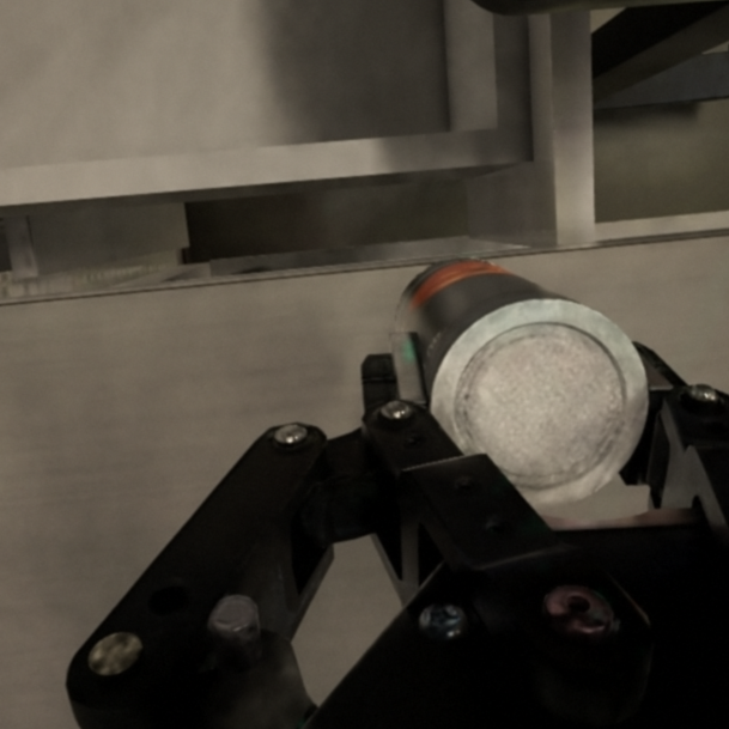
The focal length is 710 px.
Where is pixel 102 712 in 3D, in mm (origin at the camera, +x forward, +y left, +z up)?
(72, 26, -35)

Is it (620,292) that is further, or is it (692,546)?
(620,292)

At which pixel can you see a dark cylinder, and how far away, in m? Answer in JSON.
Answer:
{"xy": [474, 283], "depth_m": 0.159}

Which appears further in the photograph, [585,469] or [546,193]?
[546,193]

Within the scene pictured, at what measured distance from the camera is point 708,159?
117.3 centimetres

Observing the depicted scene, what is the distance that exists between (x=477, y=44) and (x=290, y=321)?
0.185m

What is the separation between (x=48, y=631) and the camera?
0.938ft

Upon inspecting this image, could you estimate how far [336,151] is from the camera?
32.6 centimetres

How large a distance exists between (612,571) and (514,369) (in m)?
0.047

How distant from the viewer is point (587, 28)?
0.293 meters

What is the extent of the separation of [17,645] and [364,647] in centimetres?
14.0

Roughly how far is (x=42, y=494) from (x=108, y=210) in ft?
1.450

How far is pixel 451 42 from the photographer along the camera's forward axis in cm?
41.2

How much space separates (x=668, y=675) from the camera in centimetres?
7.5

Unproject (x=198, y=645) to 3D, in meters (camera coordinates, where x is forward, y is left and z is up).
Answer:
(0.081, 0.019, -0.032)

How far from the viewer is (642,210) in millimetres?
1183

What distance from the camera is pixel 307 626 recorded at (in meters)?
0.292
